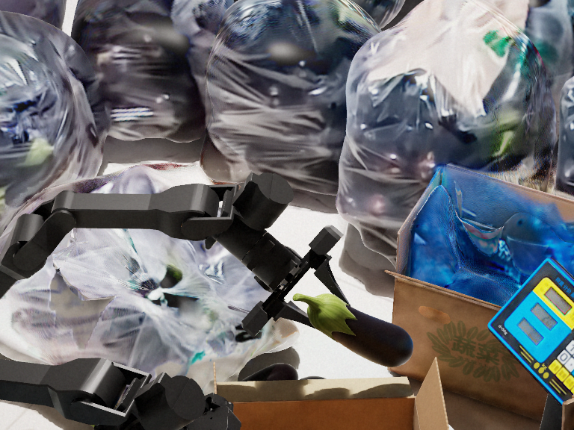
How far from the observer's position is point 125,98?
3.375m

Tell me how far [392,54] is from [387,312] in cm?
45.3

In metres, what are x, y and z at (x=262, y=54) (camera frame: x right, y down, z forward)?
(-0.043, -0.285, 3.231)

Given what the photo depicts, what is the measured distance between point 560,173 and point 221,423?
3.471ft

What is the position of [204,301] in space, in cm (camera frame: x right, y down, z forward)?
(-13.0, 13.7, 285.5)

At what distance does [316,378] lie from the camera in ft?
9.730

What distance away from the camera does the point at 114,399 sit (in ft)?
7.116

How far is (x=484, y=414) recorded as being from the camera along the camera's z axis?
9.816 feet

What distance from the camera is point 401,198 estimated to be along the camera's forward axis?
10.086 feet

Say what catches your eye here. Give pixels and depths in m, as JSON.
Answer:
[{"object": "purple eggplant", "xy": [354, 330], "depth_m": 2.514}]

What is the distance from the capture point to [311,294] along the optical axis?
10.509 ft

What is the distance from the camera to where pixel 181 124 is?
3.412 metres

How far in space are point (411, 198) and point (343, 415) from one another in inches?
21.76

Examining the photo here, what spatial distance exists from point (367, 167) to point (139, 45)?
536 mm

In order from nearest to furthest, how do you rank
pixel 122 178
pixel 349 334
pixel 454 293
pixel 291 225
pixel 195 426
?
pixel 195 426 < pixel 349 334 < pixel 454 293 < pixel 122 178 < pixel 291 225

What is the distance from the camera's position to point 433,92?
3004mm

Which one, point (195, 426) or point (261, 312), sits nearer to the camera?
point (195, 426)

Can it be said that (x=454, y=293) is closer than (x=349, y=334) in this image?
No
